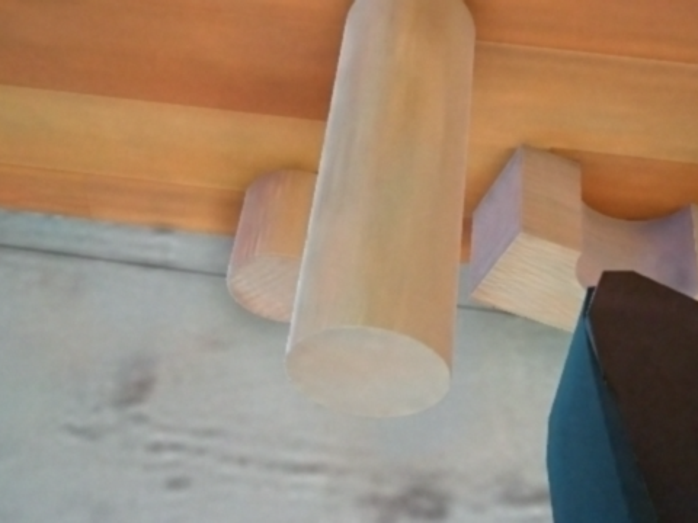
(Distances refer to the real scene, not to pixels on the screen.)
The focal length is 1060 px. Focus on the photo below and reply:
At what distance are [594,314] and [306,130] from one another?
7.41 inches

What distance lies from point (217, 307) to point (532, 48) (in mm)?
109

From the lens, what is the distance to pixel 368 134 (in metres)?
0.20

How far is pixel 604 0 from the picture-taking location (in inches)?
8.81

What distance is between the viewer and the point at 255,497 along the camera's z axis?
25.3 centimetres

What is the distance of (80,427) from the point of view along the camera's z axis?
10.33 inches

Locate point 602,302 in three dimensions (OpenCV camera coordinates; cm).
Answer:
(2.0, 0.3, 8.3)

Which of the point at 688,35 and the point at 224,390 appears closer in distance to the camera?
the point at 688,35

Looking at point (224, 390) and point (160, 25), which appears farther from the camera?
point (224, 390)

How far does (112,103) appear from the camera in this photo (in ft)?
0.87

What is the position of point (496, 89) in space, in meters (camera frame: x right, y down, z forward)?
(0.034, -0.040, 0.247)

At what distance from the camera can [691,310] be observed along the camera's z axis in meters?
0.08

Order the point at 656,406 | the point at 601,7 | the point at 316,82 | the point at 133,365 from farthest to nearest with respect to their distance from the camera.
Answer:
the point at 133,365 → the point at 316,82 → the point at 601,7 → the point at 656,406

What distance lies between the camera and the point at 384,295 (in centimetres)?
17.3

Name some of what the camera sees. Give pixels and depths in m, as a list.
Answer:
- tall wooden cylinder (415, 154): 0.193 m

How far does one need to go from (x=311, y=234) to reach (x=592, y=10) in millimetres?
84

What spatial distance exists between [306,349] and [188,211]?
0.420 ft

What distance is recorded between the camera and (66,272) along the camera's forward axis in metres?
0.29
